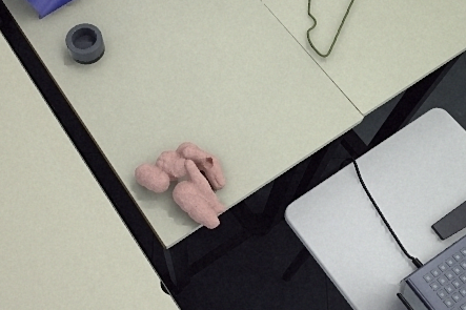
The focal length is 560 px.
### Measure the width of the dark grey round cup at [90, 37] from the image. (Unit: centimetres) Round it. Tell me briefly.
Just about 6 cm.

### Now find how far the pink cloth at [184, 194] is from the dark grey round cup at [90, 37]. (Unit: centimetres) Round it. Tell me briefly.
It comes to 35 cm.

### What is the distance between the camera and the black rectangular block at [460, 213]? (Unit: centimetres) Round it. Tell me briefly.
Around 104 cm.

